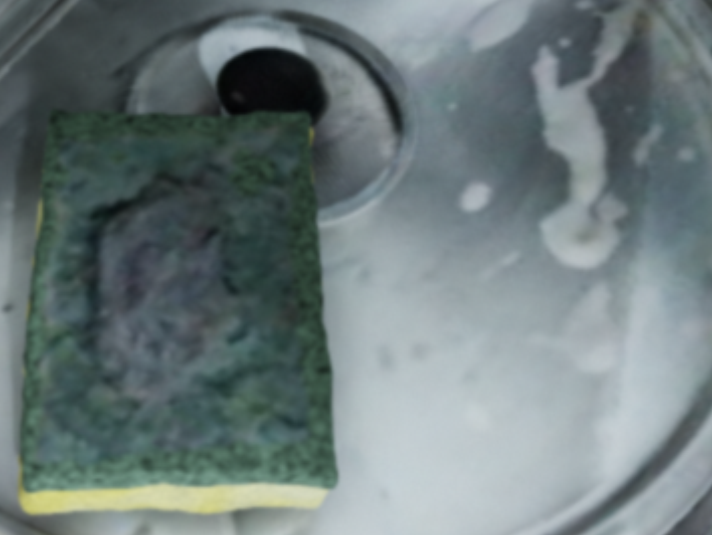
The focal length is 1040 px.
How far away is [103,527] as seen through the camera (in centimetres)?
24.9

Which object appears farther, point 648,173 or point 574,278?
point 648,173

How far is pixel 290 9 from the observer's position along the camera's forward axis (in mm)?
332

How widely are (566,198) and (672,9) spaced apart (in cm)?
9.4

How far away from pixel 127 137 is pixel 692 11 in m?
0.200

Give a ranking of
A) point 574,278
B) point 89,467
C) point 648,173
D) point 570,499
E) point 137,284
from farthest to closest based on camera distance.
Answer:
point 648,173
point 574,278
point 570,499
point 137,284
point 89,467

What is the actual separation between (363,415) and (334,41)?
12.7 centimetres

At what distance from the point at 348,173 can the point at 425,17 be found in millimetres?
66

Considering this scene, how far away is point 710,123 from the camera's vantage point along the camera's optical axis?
0.342m

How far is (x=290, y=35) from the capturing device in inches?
13.05

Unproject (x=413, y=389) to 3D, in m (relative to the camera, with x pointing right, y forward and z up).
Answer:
(0.015, 0.274, -0.032)

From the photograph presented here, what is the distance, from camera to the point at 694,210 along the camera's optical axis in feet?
1.053

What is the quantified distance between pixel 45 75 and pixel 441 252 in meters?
0.130

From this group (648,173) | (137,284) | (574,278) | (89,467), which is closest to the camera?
(89,467)

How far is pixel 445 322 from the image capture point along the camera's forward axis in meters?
0.284

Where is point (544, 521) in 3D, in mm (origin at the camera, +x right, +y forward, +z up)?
(46, 267, -63)

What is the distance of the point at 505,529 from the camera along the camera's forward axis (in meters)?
0.264

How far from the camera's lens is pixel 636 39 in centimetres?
35.5

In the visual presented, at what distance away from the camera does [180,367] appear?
0.241m

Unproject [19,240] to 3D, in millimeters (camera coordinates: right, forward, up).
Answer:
(-93, 279, 7)

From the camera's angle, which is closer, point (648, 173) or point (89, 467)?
point (89, 467)

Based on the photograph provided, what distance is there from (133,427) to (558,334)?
0.120 metres

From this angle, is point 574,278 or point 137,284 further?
point 574,278
